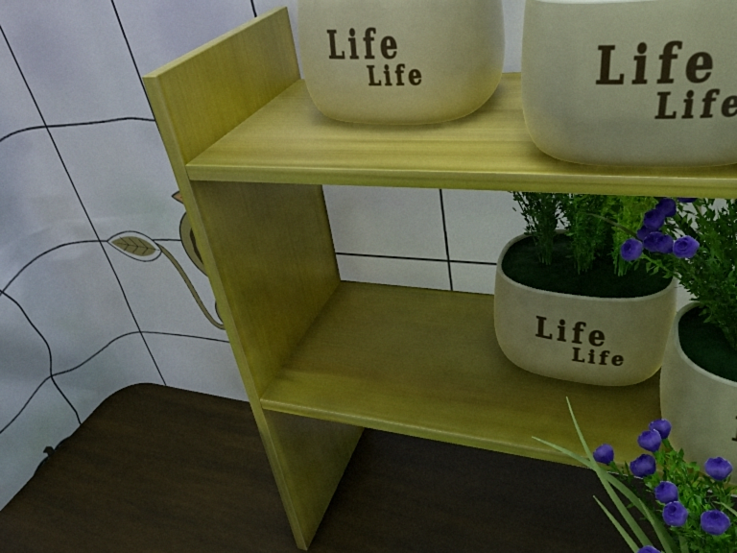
Question: Please tell me the depth of the purple flowered plant at 710,531 as seen from the camera.
a: 23.9 centimetres
b: 51.4 centimetres
c: 110.5 centimetres
d: 11.1 centimetres
Answer: a: 23.9 centimetres

Question: Please tell me the depth of the point at 111,525 as seen from the camera.
a: 17.0 centimetres
b: 58.7 centimetres
c: 31.6 centimetres
Answer: b: 58.7 centimetres

Question: Please tell me the depth of the point at 93,529 as seen from the camera.
a: 101.4 centimetres
b: 58.7 centimetres
Answer: b: 58.7 centimetres

Question: Please tell me the depth of the point at 442,483 as seen from the camera.
a: 56.7 centimetres
b: 32.3 centimetres
Answer: a: 56.7 centimetres

